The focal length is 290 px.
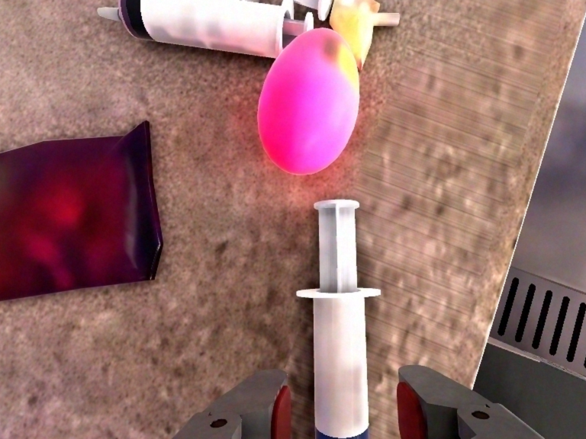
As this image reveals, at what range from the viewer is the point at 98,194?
0.736ft

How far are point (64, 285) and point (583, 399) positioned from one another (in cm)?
89.3

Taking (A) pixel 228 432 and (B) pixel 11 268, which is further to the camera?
(B) pixel 11 268

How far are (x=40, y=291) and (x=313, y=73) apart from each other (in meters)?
0.234

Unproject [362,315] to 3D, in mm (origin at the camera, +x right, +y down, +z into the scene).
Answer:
(44, 58, 174)

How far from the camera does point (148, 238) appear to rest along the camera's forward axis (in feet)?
0.716

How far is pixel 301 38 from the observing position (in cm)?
17.3

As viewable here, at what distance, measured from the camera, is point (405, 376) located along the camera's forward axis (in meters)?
0.144

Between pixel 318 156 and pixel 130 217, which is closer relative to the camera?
pixel 318 156

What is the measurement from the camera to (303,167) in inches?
6.97

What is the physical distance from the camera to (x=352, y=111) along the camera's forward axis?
17.3cm

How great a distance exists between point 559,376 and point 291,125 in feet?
2.589

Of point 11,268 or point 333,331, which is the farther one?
point 11,268

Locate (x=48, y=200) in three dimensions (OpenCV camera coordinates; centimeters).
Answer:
(-16.8, -1.4, 22.8)

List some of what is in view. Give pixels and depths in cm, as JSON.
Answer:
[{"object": "white syringe", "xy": [330, 392], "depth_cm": 16.5}, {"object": "pink egg", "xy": [300, 97], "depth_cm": 15.9}, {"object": "dark red packet", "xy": [52, 227], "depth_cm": 22.5}]

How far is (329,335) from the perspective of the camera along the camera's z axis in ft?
0.554

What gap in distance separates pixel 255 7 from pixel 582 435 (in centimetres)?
92.0

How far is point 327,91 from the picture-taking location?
16.0cm
